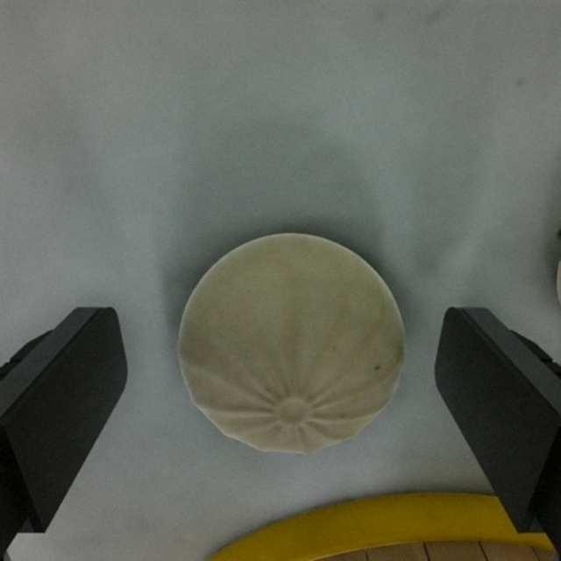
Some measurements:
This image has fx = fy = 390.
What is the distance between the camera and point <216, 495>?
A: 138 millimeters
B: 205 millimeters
A: 138 millimeters
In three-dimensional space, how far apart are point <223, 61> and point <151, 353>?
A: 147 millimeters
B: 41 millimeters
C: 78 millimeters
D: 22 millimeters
C: 78 millimeters
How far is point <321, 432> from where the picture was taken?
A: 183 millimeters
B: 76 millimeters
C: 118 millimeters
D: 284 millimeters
B: 76 millimeters
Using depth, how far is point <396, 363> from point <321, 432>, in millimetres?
21 millimeters
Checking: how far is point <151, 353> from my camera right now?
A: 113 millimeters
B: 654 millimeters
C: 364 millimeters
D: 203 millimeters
A: 113 millimeters
